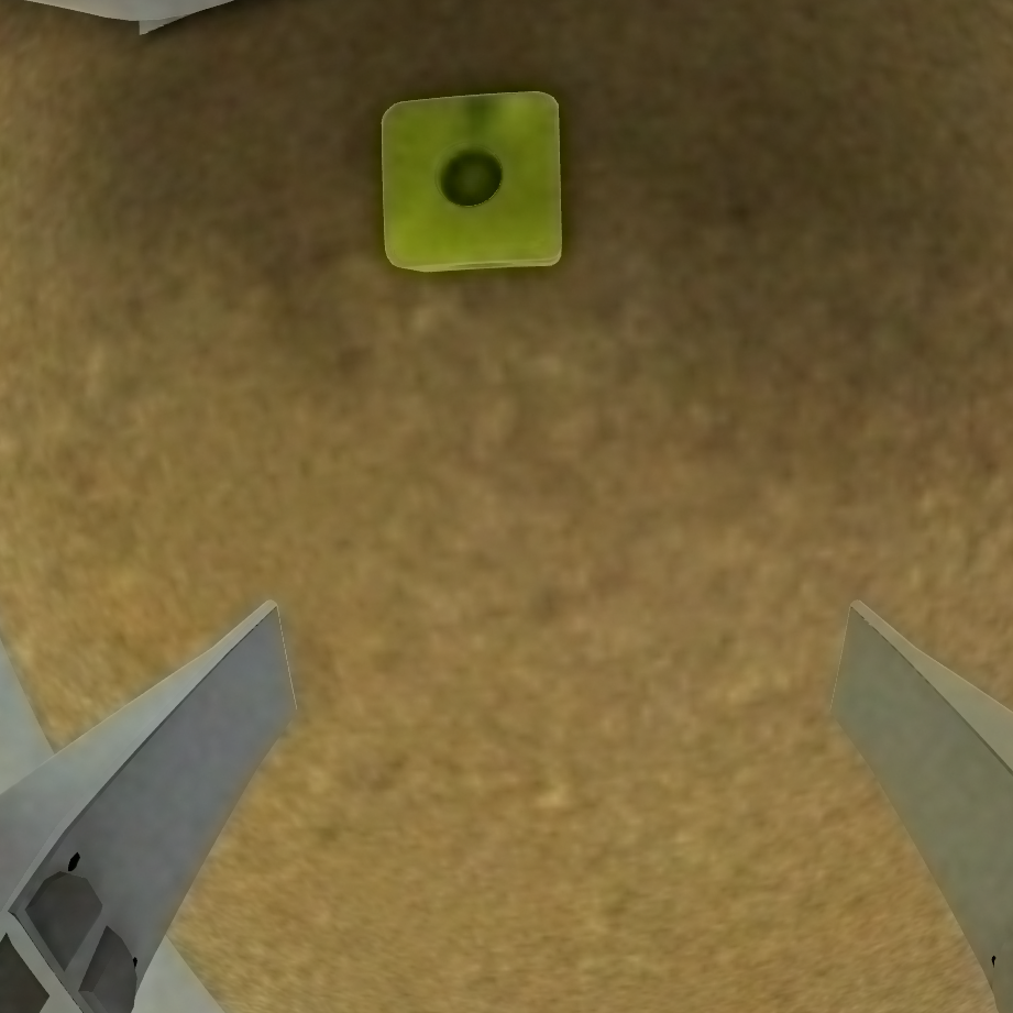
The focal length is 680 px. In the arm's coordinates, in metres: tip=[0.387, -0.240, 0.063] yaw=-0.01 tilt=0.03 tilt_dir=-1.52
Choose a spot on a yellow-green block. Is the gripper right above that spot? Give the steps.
Yellow-green block: pixel (471, 187)
Going straight down, the gripper lands at: (562, 495)
Gap right in the picture: about -0.018 m
Gap up in the picture: about 0.070 m
Picture right, in the arm's axes = (cos(yaw), sin(yaw)) = (cos(-0.01), sin(-0.01)) = (1.000, -0.010)
Picture up, in the arm's axes = (-sin(yaw), cos(yaw)) = (0.010, 1.000)
Move = gap right * picture right + gap up * picture up = -0.018 * (1.000, -0.010) + 0.070 * (0.010, 1.000) = (-0.017, 0.070) m
Goal = tip + move = (0.387, -0.240) + (-0.017, 0.070) = (0.370, -0.170) m
Distance to move = sqrt((-0.017)^2 + 0.070^2) = 0.072 m
Lined up (within 0.02 m)? 0.072 >= 0.02, so no
